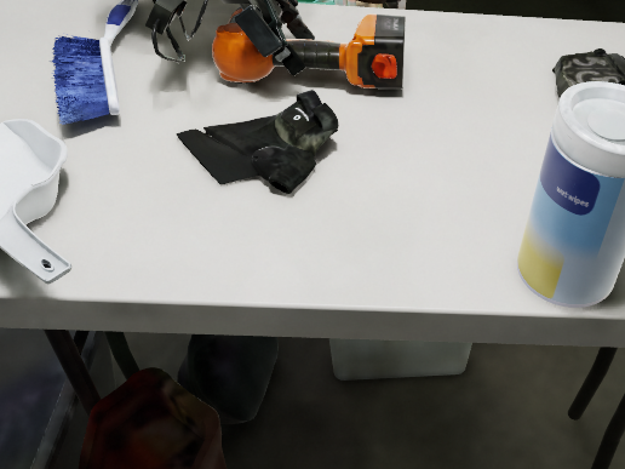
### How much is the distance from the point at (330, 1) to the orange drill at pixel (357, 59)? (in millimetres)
approx 463 millimeters

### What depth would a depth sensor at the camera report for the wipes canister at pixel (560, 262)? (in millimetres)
Around 727 millimeters.

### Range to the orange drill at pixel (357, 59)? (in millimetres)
The depth is 996 millimeters.

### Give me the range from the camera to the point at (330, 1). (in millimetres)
1413 millimeters, roughly.

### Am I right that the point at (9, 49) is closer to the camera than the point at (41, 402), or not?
yes

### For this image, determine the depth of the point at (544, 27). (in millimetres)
It's roughly 1151 millimeters from the lens.

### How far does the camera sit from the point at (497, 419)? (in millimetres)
Around 1640 millimeters.

